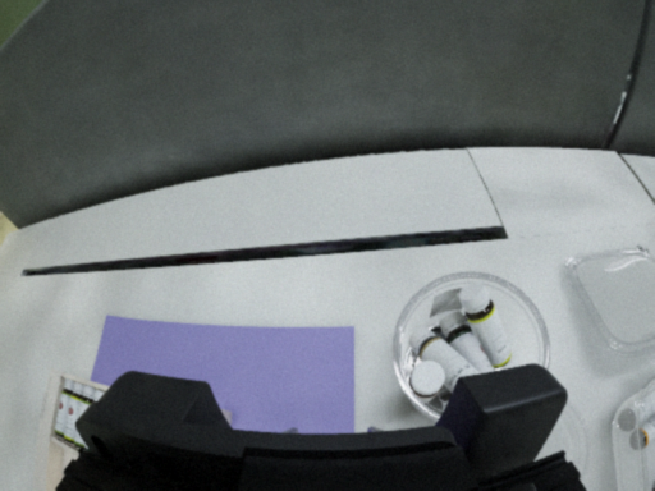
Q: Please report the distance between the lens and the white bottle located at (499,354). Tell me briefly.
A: The camera is 20.4 centimeters from the white bottle located at (499,354).
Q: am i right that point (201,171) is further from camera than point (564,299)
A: Yes
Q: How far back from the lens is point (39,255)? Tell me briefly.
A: Looks like 45.9 centimeters.
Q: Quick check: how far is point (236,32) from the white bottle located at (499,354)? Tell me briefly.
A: Somewhere around 44.8 centimeters.
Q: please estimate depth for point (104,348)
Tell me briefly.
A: About 29.9 centimeters.
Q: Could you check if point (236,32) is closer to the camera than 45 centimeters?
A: Yes
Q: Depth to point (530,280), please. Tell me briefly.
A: It's about 27.0 centimeters away.
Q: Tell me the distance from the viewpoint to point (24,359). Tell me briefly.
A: 30.3 centimeters.
